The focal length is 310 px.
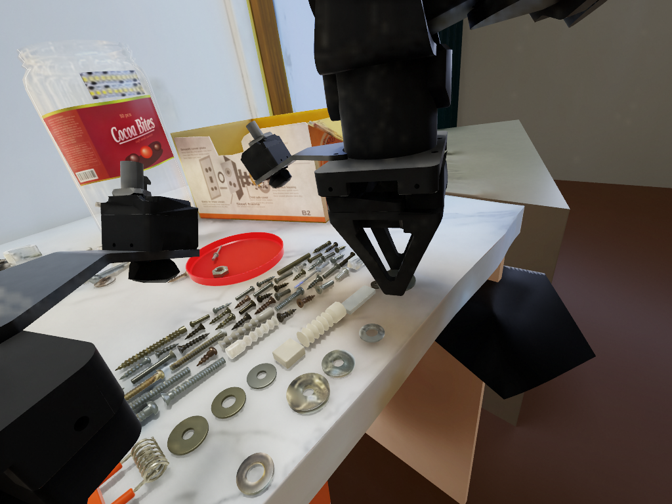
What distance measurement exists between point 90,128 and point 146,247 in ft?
1.015

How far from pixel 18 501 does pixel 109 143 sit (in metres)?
0.360

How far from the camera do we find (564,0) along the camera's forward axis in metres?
0.224

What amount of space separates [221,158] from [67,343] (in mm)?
397

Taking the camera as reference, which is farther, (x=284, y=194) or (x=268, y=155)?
(x=284, y=194)

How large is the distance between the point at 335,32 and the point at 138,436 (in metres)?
0.166

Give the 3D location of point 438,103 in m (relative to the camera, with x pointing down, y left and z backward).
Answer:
(-0.081, -0.056, -0.167)

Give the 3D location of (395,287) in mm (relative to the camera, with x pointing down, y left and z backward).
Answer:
(26, -42, -220)

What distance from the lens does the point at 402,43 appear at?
13.6 cm

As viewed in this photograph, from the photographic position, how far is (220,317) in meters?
0.252

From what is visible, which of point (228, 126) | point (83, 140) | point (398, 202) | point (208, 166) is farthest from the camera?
point (228, 126)

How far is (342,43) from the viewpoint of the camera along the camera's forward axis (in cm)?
14.2

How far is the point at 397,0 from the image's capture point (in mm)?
128

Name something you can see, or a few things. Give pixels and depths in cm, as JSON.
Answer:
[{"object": "metal washer", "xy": [188, 444], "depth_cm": 16.0}, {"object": "red lid", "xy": [251, 264], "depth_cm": 32.8}]

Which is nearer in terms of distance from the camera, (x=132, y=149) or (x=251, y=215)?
(x=132, y=149)

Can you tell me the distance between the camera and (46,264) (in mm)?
94

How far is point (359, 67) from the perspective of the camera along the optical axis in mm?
153

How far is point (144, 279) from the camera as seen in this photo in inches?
4.63
